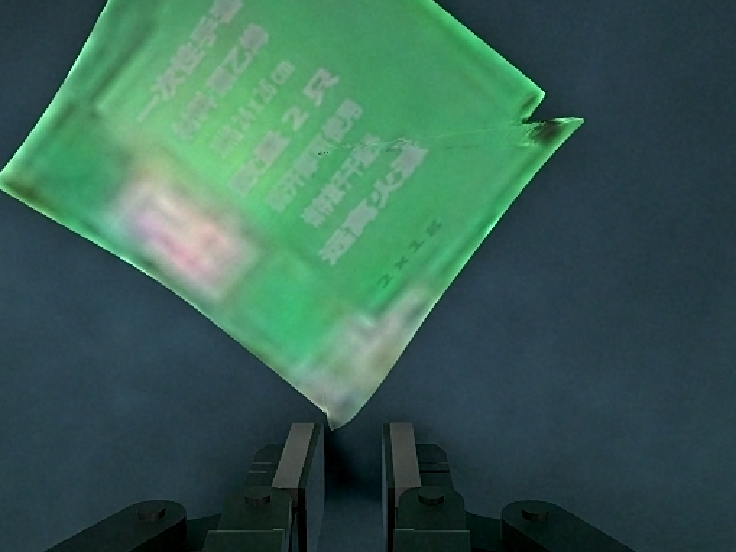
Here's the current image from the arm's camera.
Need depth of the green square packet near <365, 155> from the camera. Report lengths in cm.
20.0
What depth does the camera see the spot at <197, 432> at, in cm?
22.0
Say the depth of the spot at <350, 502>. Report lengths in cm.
22.3
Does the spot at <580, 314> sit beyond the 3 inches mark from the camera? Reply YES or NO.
YES
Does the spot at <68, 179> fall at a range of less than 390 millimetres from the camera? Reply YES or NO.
YES
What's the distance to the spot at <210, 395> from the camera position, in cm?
21.8
